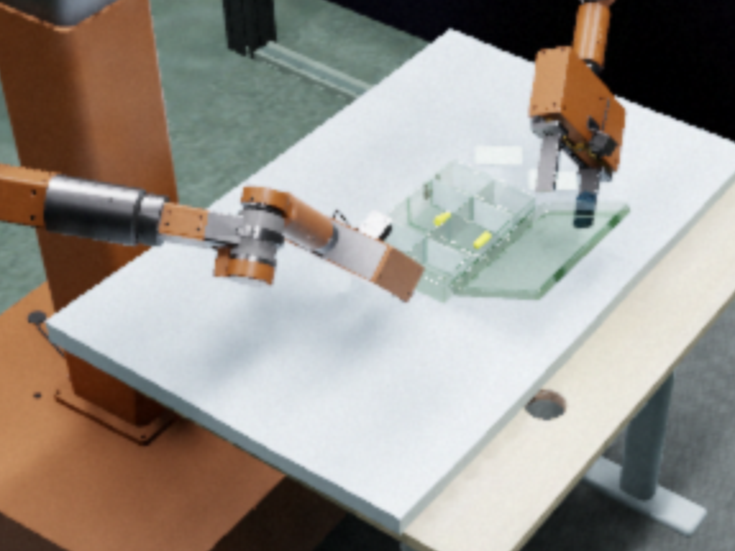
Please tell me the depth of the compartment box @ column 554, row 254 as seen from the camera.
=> 171 cm.
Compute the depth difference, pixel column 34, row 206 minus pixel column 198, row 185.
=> -151 cm.
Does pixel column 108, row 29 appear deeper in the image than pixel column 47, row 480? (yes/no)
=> No.
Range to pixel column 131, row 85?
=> 183 cm.
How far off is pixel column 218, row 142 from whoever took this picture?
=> 311 cm.
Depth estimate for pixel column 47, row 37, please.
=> 174 cm.
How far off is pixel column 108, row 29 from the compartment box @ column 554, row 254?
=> 57 cm.
